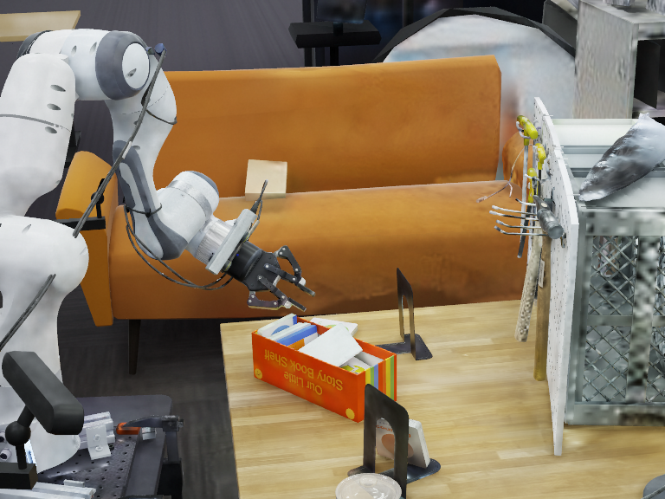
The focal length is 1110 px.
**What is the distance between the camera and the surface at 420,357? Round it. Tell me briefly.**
The depth is 2.2 m.

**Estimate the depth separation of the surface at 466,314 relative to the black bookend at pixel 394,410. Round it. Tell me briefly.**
Depth difference is 0.7 m.

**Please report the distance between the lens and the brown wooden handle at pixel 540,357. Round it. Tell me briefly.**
Depth: 1.9 m.

